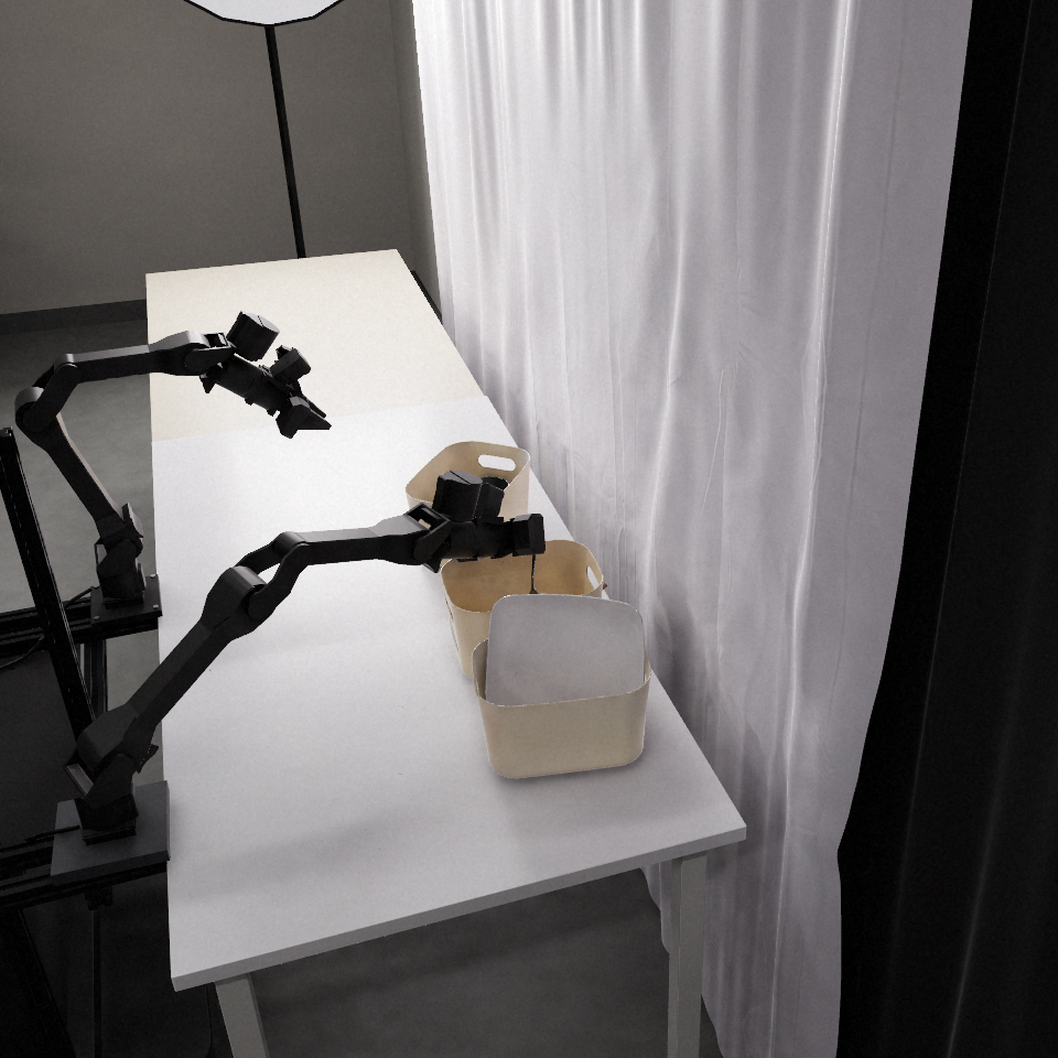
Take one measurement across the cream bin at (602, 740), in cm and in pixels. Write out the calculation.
Physical size ≈ 23.9 cm
Edges: (478, 706), (645, 717)
Size in the image = sqrt((645 - 478)^2 + (717 - 706)^2) = 167 px
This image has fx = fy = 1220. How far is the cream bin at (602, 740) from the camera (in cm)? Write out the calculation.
Distance from the camera = focal length * physical size / size in the image = 1220 * 23.9 / 167 = 174.6 cm
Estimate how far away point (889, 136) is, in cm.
114.5
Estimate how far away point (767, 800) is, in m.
1.801
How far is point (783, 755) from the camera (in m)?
1.710
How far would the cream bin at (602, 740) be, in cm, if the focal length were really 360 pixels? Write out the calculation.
Distance from the camera = focal length * physical size / size in the image = 360 * 23.9 / 167 = 51.5 cm
